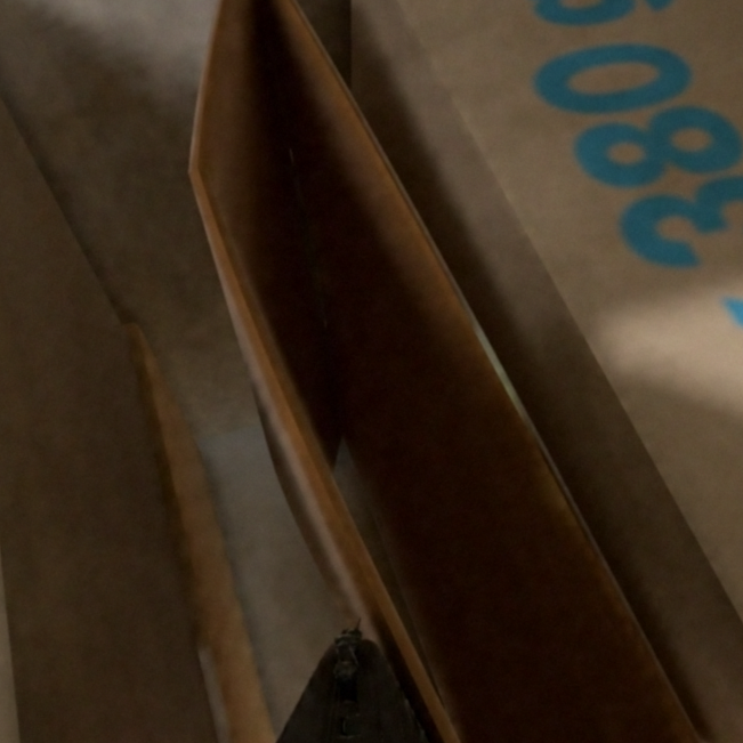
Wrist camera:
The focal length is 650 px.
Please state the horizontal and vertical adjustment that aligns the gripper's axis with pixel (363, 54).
Move 0.006m right and 0.092m up.
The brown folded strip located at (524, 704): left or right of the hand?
Right.
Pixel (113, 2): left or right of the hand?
Left.
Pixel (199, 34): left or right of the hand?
Left.
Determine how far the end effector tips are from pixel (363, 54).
Close to 0.195m.
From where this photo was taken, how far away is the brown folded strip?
The camera is 0.215m from the brown folded strip.
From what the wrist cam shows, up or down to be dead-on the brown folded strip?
Head down to aim at the brown folded strip.
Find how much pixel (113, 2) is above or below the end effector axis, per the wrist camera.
0.104m up in the wrist view.
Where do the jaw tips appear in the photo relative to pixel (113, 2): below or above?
In the photo, the jaw tips are below pixel (113, 2).
